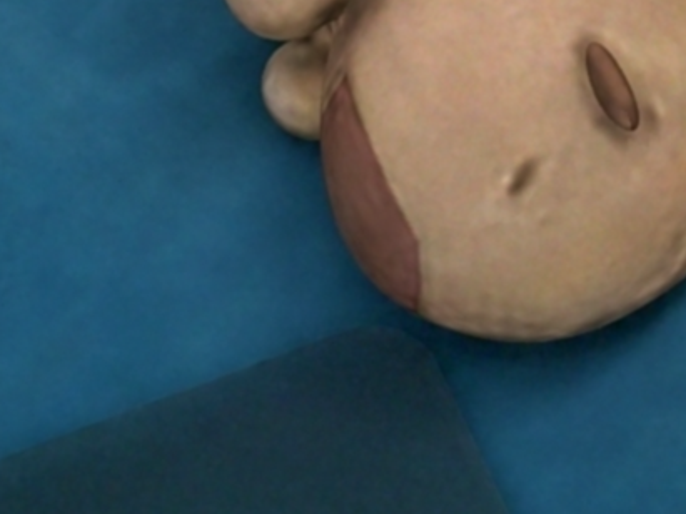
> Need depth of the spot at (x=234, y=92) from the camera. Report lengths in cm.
85.4 cm
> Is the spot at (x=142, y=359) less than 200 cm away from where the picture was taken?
Yes
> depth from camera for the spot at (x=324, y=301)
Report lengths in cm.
82.0 cm
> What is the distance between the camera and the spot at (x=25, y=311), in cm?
82.2 cm
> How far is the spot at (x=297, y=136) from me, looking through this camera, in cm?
83.3 cm
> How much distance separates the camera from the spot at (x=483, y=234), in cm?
74.3 cm
